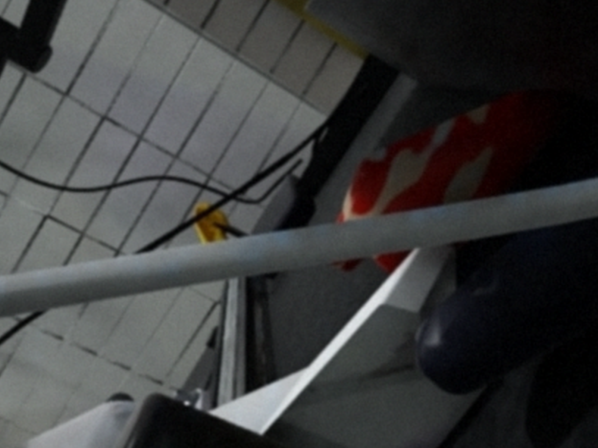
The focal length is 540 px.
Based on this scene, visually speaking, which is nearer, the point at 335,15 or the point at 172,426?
the point at 172,426

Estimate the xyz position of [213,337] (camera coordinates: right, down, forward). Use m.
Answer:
(-0.093, 0.127, 0.665)

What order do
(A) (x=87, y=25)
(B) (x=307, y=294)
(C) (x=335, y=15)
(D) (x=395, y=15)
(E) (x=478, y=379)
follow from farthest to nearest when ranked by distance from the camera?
(A) (x=87, y=25)
(B) (x=307, y=294)
(C) (x=335, y=15)
(D) (x=395, y=15)
(E) (x=478, y=379)

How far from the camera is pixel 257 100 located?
105.6 cm

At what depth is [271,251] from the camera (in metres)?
0.066

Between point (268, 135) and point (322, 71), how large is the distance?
0.166 metres

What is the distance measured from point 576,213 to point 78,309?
124.4 centimetres

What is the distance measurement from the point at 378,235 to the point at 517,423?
0.412 ft

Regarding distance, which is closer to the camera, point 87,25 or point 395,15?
point 395,15

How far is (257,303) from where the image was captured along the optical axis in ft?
1.741

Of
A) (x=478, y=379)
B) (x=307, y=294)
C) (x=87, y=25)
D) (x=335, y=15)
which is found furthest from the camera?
(x=87, y=25)

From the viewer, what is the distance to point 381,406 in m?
0.184

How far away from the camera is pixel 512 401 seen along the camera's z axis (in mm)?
168

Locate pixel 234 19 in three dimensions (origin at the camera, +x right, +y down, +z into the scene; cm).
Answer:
(-11.7, -38.1, 100.3)

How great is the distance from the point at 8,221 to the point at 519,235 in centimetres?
116.8

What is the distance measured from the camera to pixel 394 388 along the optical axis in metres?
0.181

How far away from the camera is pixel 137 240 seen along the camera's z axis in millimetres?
1153

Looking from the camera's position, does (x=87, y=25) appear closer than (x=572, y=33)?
No

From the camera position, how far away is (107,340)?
1.229m

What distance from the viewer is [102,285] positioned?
6.8cm

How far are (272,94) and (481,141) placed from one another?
881 millimetres

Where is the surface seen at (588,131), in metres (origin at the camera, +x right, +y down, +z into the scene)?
(0.113, -0.036, 0.196)

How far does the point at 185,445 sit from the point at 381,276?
7.03 inches
